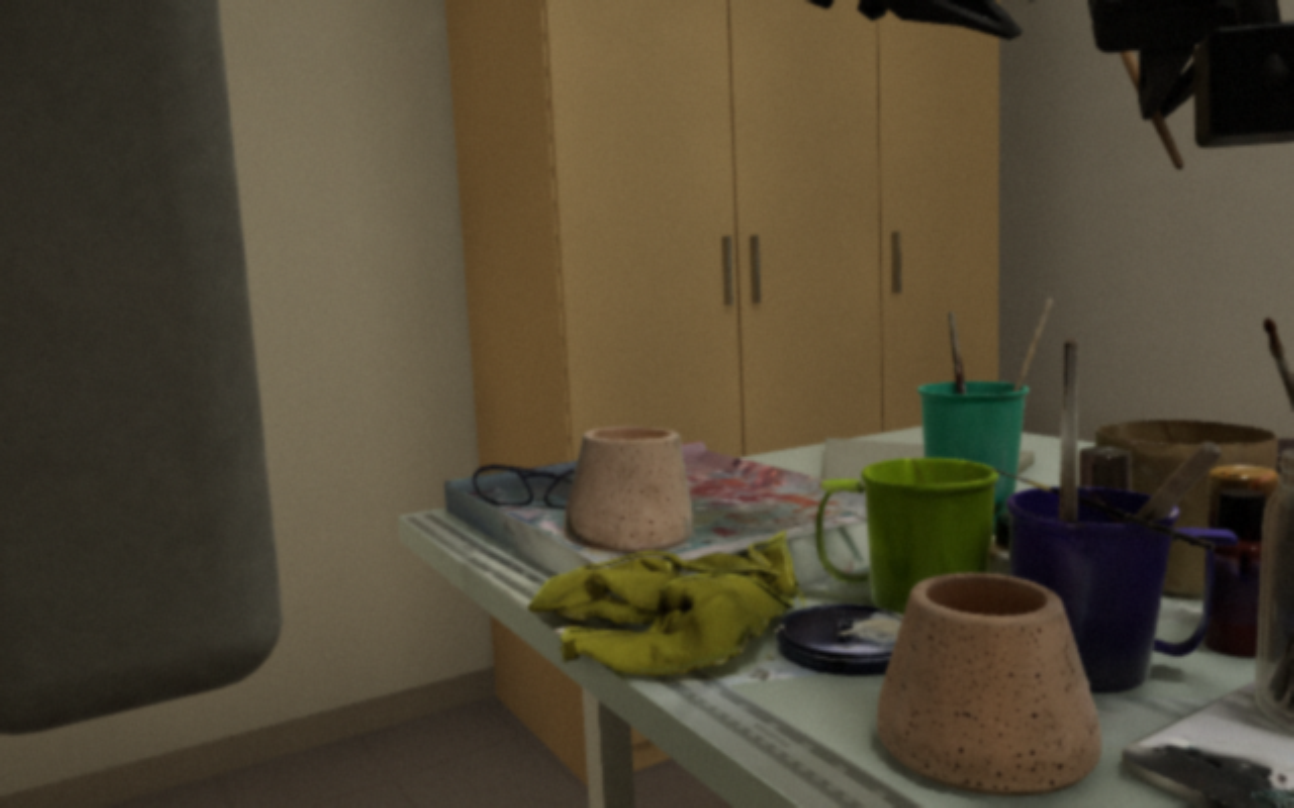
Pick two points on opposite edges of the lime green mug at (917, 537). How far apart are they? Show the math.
Actual size ≈ 11.6 cm
Edge pixels: (816, 537), (992, 537)
Size in the image = 992 − 816 = 176 px
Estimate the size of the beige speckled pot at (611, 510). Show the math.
Actual size ≈ 9.8 cm
Edge pixels: (570, 488), (689, 488)
Size in the image = 689 − 570 = 119 px
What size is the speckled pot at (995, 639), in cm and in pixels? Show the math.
Actual size ≈ 10.7 cm
Edge pixels: (989, 573), (989, 795)
Size in the image = 795 − 573 = 222 px
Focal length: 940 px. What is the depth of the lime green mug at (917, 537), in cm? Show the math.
Depth = focal length × actual size / size in the image = 940 × 11.6 / 176 = 62.0 cm
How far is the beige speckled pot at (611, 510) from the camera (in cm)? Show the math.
Depth = focal length × actual size / size in the image = 940 × 9.8 / 119 = 77.4 cm
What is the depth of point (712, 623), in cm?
54.3
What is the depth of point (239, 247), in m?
0.290
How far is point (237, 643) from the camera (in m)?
0.291
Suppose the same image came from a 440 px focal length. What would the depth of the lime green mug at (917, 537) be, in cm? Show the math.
Depth = focal length × actual size / size in the image = 440 × 11.6 / 176 = 29.0 cm
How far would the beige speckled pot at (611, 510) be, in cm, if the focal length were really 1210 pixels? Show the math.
Depth = focal length × actual size / size in the image = 1210 × 9.8 / 119 = 99.6 cm
